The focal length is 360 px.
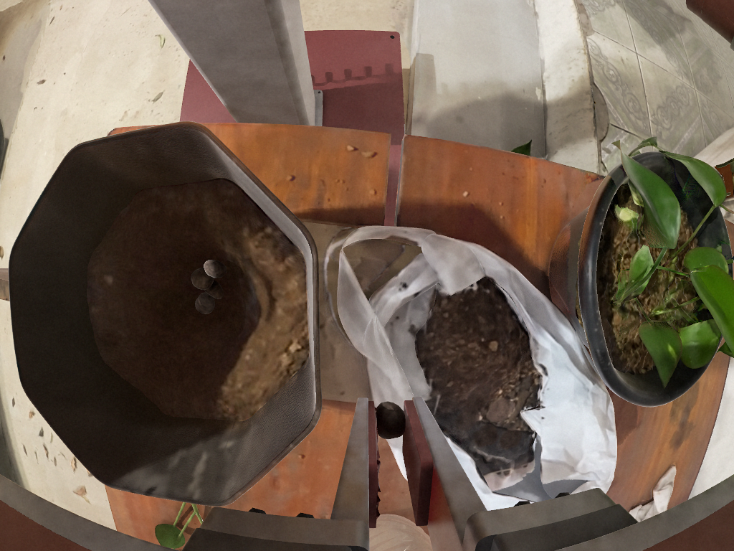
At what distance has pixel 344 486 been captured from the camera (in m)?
0.066

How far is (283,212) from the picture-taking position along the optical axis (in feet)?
0.438

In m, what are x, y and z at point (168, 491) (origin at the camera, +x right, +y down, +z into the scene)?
(-0.098, 0.107, 0.136)

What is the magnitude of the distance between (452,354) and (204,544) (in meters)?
0.239

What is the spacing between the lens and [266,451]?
150 millimetres

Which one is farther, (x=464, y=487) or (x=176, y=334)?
(x=176, y=334)

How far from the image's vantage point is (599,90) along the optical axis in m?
0.726

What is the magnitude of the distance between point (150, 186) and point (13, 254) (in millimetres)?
96

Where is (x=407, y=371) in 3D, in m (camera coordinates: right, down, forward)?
(0.031, 0.072, 0.263)

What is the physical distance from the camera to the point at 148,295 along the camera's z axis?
0.207m

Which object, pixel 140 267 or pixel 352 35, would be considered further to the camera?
pixel 352 35

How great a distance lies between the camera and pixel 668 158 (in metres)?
0.201

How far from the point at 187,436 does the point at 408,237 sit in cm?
20.3

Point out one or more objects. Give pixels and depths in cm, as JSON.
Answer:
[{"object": "potted plant", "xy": [654, 303], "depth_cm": 23.8}, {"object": "dark octagonal pot", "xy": [192, 396], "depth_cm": 20.9}]

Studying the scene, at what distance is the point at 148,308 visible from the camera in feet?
0.681

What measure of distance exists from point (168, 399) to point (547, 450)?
296mm

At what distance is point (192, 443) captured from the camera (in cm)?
18.1

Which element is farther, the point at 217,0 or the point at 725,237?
the point at 217,0
